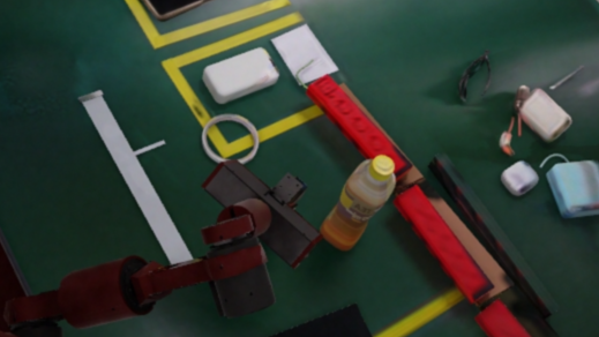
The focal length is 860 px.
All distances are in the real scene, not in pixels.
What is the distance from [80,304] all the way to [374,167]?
1.358 ft

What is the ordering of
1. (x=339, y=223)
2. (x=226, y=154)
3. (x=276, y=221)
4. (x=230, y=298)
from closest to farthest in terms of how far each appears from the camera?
(x=230, y=298) → (x=276, y=221) → (x=339, y=223) → (x=226, y=154)

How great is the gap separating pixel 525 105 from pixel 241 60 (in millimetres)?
501

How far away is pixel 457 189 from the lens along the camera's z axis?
4.573ft

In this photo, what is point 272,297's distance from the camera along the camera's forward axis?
951mm

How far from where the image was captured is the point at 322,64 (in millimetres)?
1488

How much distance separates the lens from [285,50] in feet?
4.871

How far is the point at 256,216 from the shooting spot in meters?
1.006

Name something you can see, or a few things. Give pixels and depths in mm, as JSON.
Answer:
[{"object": "long red block", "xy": [519, 332], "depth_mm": 1282}, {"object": "light grey flat strip", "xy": [106, 124], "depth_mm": 1341}, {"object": "light blue box", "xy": [574, 194], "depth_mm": 1435}]

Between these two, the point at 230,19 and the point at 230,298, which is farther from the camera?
the point at 230,19

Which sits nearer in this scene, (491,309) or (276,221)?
(276,221)

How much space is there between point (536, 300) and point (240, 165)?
1.718ft

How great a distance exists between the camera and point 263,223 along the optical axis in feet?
3.390

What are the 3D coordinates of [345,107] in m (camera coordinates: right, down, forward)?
(0.075, -0.098, 1.401)

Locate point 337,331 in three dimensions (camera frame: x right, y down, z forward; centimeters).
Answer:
(5.6, 23.9, 126.4)

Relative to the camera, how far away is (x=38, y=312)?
1.063 m

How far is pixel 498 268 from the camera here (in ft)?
4.436

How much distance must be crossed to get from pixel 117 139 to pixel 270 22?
35.7 cm
